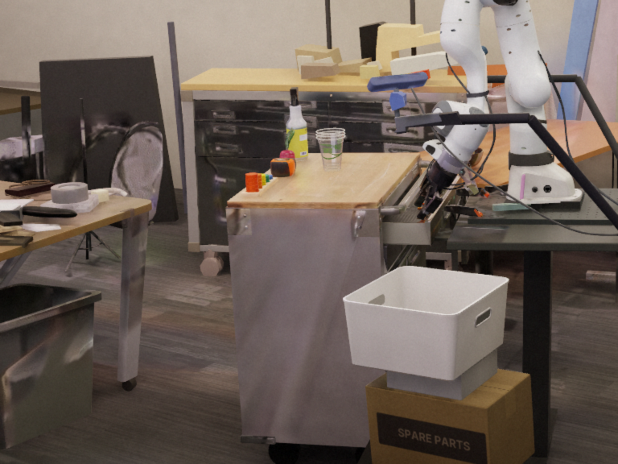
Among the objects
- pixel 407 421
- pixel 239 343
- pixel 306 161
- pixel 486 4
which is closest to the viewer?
pixel 407 421

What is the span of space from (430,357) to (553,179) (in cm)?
134.8

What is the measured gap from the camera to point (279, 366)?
12.838 feet

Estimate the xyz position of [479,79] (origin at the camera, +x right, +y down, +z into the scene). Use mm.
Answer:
(484, -432, 3686)

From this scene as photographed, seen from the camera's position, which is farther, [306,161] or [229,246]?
[306,161]

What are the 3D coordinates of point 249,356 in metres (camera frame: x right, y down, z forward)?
(-0.181, 0.375, 3.931)

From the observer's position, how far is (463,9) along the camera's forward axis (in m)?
3.610

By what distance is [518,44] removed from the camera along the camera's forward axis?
3743 mm

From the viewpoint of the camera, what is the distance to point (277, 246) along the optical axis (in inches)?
150.20

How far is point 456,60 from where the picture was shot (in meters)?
3.679

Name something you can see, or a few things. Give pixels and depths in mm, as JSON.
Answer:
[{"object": "clear cup", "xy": [329, 153], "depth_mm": 4110}]

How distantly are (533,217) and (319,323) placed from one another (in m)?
0.698

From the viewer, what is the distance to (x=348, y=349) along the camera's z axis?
12.604 feet

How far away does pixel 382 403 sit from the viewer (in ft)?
9.110

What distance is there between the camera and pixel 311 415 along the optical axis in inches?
154.67

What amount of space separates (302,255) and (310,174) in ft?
1.335

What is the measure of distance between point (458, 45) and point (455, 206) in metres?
0.498

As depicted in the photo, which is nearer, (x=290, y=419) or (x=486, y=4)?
(x=486, y=4)
